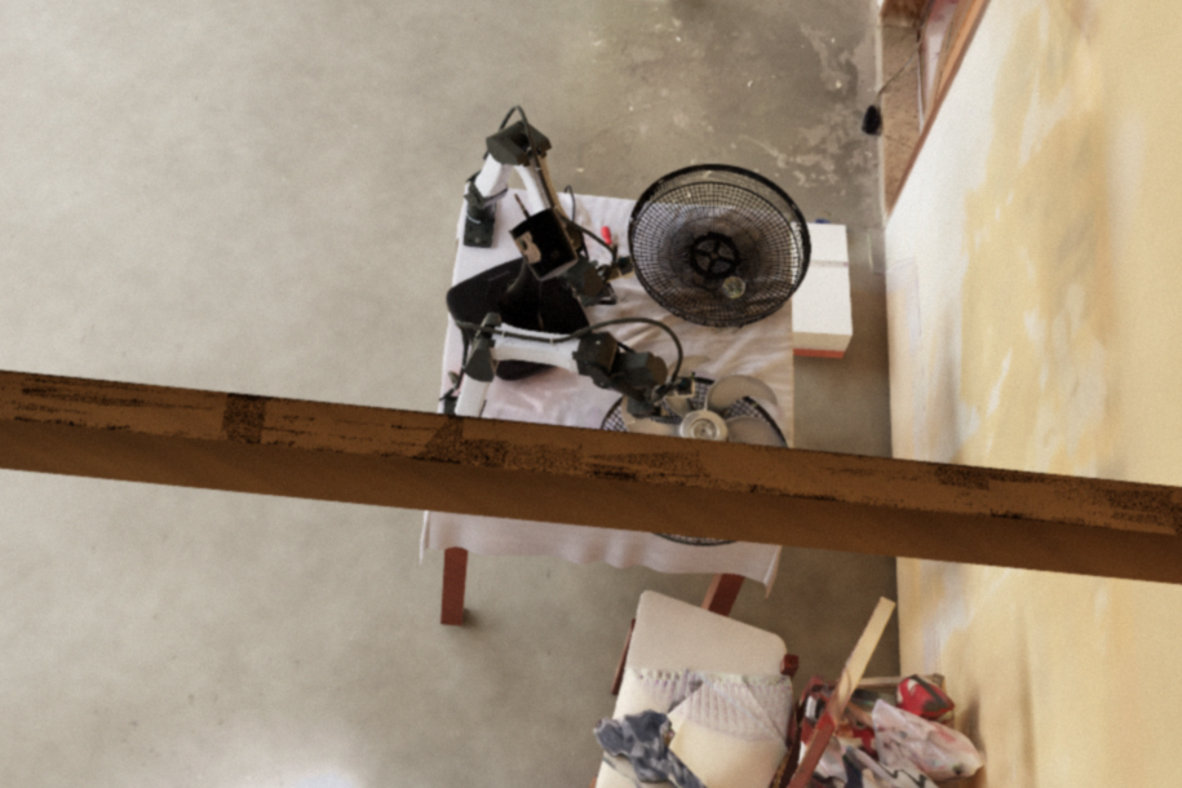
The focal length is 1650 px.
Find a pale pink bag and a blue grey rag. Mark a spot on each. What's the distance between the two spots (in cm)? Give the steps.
Pale pink bag: pixel (948, 764), depth ≈ 354.4 cm
Blue grey rag: pixel (649, 743), depth ≈ 367.4 cm
Gap across the image ≈ 63.2 cm
Depth gap = 367.4 − 354.4 = 13.0 cm
Distance = √(gap across the image² + depth gap²) = √(63.2² + 13.0²) = 64.5 cm
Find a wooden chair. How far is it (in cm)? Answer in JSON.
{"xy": [682, 637], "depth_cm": 386.1}
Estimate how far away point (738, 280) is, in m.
3.909
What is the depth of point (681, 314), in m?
3.860
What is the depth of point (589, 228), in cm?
400.5
